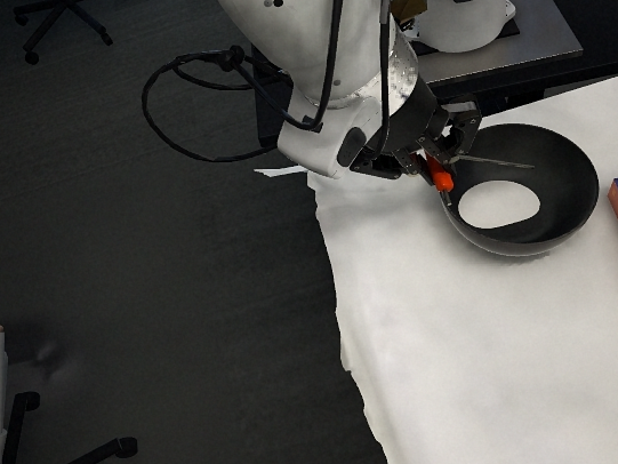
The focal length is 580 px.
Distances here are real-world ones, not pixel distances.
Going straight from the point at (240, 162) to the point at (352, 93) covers 1.68 metres.
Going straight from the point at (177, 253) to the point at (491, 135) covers 1.36 metres.
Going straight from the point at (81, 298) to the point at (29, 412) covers 0.37 metres.
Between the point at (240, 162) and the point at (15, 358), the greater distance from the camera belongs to the point at (240, 162).
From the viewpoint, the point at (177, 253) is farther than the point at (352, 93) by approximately 1.47 metres.
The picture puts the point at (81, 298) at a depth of 1.86 metres.
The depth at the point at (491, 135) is 0.72 metres.
